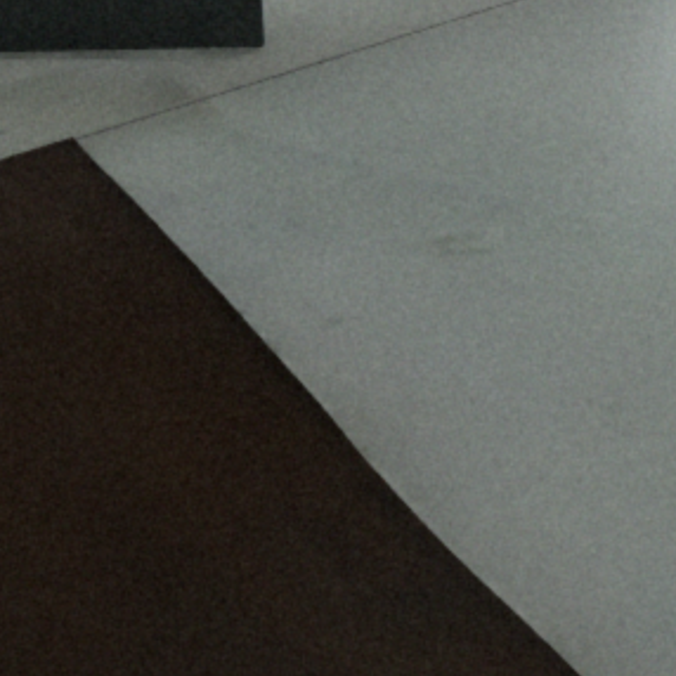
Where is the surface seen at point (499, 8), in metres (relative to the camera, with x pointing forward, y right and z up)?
(0.706, 0.135, 0.269)

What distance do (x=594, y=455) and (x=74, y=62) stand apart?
0.505 meters

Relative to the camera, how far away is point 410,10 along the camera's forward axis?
70.3 cm

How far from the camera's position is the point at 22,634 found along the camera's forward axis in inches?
10.14

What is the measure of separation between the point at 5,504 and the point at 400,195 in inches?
11.64

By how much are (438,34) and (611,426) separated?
429 millimetres

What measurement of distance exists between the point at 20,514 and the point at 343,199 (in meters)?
0.273

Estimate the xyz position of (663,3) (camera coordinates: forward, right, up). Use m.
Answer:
(0.713, 0.274, 0.273)

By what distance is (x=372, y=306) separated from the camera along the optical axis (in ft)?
1.328

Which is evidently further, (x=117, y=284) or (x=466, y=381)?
(x=117, y=284)

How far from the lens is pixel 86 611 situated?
0.265 m

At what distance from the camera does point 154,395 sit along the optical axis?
0.352m

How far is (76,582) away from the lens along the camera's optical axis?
0.275 meters

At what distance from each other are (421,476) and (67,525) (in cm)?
14.8

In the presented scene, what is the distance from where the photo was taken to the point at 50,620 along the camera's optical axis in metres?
0.262

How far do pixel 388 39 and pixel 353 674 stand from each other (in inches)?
21.26

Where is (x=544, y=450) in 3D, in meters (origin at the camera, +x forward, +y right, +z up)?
(0.330, 0.091, -0.050)

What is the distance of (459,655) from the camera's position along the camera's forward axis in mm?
253

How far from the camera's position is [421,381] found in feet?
1.187
